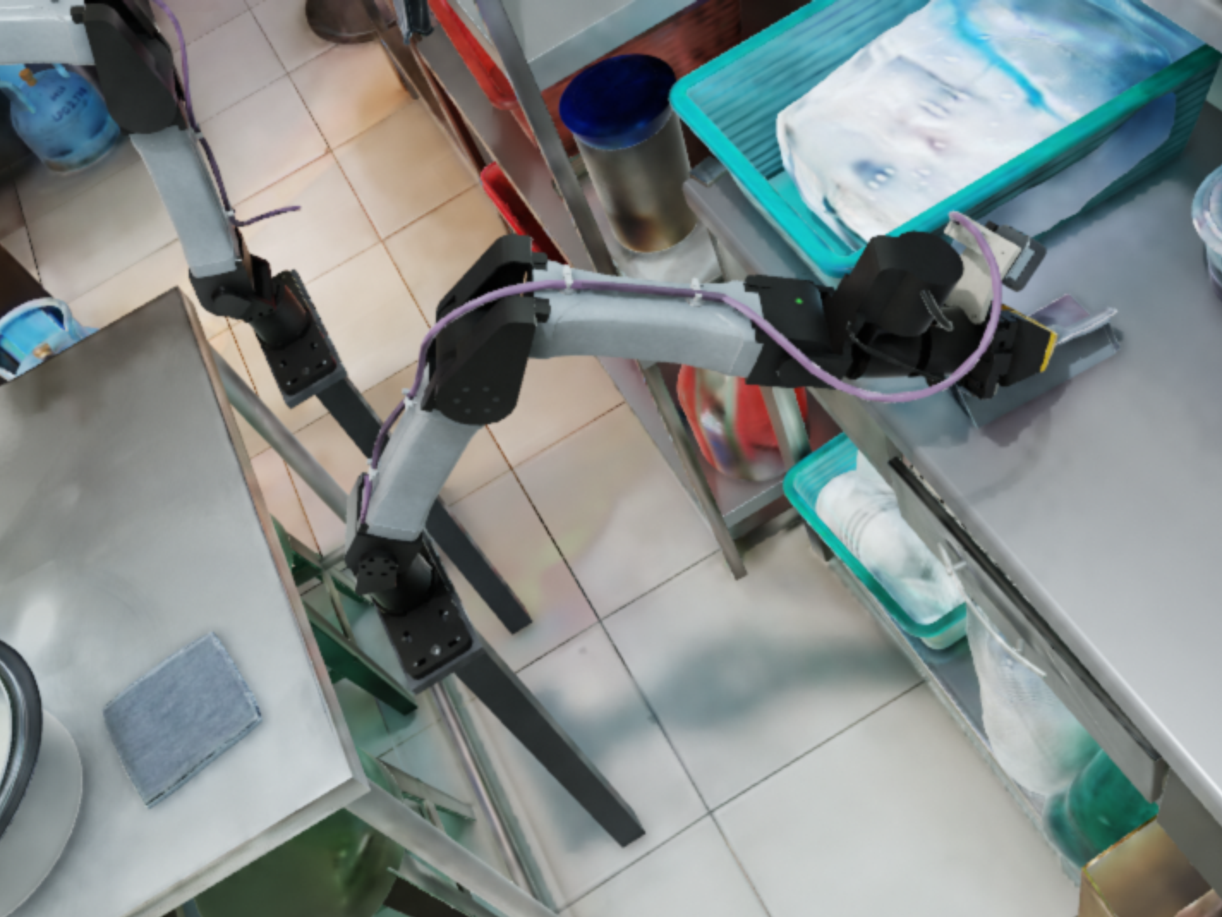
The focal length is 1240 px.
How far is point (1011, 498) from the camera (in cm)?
107.4
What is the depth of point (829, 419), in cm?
198.6
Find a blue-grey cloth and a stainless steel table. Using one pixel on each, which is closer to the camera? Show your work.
Blue-grey cloth: pixel (196, 691), depth ≈ 126.5 cm
Stainless steel table: pixel (54, 519), depth ≈ 147.2 cm
Depths: 126.5 < 147.2
Closer to the camera: blue-grey cloth
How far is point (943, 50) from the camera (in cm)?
124.8
